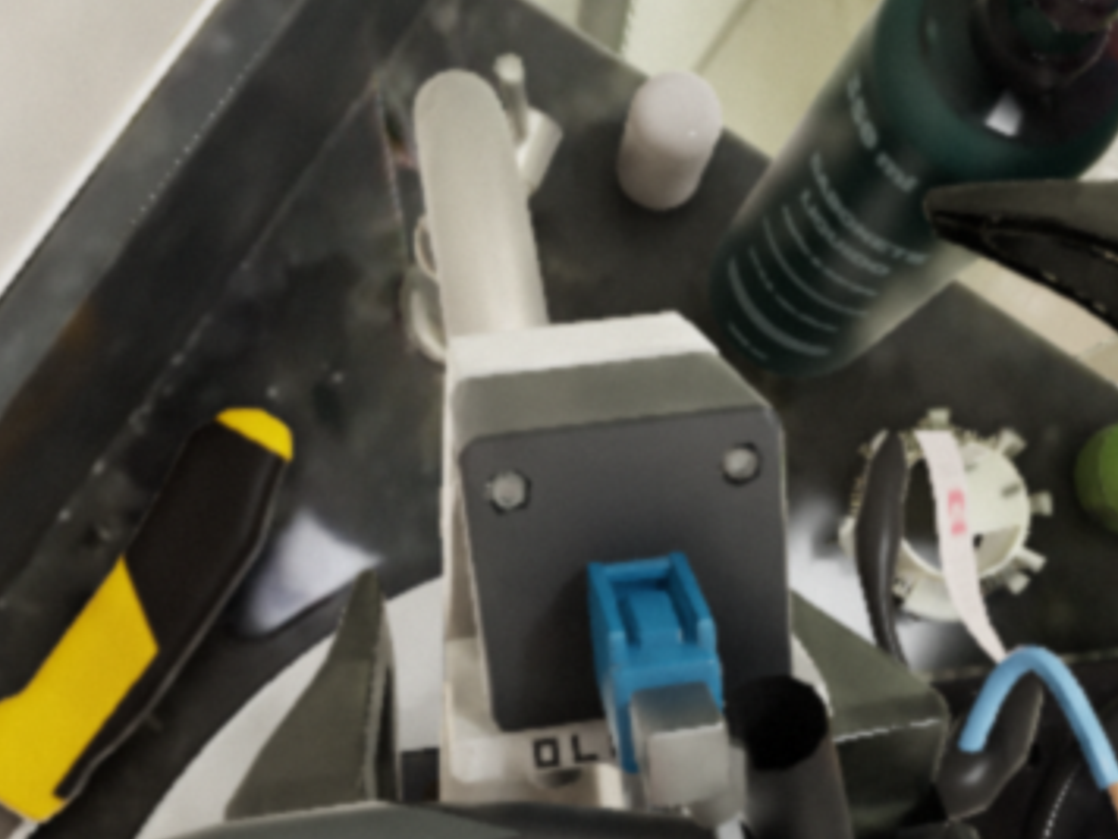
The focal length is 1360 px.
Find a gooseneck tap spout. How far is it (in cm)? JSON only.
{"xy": [456, 133], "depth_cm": 23.9}
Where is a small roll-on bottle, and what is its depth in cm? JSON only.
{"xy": [661, 114], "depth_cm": 41.4}
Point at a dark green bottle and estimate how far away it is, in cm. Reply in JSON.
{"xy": [915, 95], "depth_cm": 26.8}
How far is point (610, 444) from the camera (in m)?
0.121
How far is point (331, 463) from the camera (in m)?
0.447
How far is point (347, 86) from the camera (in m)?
0.445
